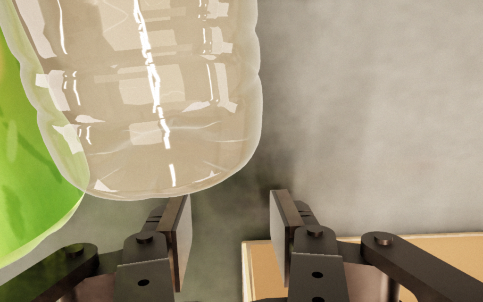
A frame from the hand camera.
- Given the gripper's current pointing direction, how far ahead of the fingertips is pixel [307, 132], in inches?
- Pixel [307, 132] is 0.4 in ahead.
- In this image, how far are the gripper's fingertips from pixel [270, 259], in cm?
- About 3.3 cm from pixel [270, 259].
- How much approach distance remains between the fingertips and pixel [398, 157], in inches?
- About 0.5 in, forward only.
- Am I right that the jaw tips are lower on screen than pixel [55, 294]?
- No.
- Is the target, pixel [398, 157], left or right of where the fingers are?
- Pretty sure it's right.
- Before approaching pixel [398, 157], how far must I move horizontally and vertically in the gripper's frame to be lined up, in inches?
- You'd move 2.8 in to the right and 0.8 in up.
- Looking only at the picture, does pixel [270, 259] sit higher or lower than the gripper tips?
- In the picture, pixel [270, 259] appears lower than the gripper tips.
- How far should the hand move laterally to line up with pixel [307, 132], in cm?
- Close to 3.2 cm to the right.
